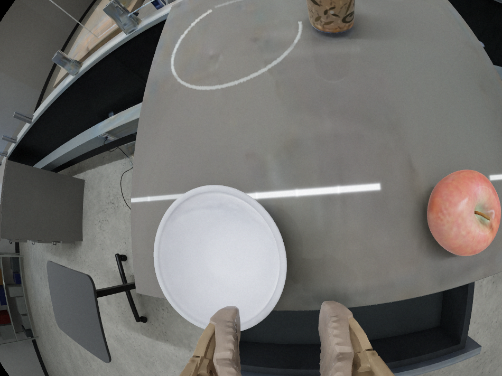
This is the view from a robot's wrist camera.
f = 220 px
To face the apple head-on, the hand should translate 6 in right and 3 in up.
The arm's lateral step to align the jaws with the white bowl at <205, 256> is 3 in left.
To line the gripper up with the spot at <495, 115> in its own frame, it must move 6 in up.
